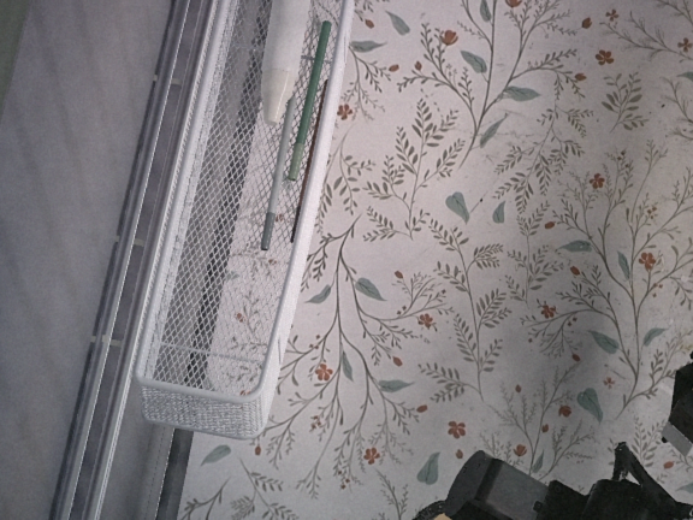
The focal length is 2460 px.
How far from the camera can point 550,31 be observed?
2.37 meters

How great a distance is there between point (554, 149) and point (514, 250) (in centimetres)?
11.0

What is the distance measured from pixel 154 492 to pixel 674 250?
531 millimetres

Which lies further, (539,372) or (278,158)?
(539,372)

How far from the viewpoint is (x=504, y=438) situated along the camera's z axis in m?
2.23

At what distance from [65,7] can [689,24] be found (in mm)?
1056

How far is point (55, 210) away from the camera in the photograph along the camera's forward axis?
1529 millimetres

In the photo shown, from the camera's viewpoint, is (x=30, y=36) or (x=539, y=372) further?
(x=539, y=372)

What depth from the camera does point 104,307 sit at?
5.825 ft

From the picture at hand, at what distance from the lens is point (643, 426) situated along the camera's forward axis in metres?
2.23

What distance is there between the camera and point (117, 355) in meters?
1.77

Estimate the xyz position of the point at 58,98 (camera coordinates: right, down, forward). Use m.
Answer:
(-0.172, -0.097, 1.471)

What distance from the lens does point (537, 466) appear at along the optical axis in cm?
222.0

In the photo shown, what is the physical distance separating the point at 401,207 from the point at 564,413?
24.9 cm

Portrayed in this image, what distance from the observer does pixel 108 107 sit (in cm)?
165.7

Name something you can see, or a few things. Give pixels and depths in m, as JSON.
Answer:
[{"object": "small white bottle", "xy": [290, 12], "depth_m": 1.955}, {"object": "white mesh basket", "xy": [297, 258], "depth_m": 1.814}, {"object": "green pen", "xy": [292, 170], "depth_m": 1.932}]

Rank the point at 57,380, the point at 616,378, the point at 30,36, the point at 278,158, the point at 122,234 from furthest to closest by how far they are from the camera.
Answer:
the point at 616,378 → the point at 278,158 → the point at 122,234 → the point at 57,380 → the point at 30,36

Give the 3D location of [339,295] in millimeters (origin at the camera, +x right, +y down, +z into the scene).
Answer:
(-6, 33, 2274)
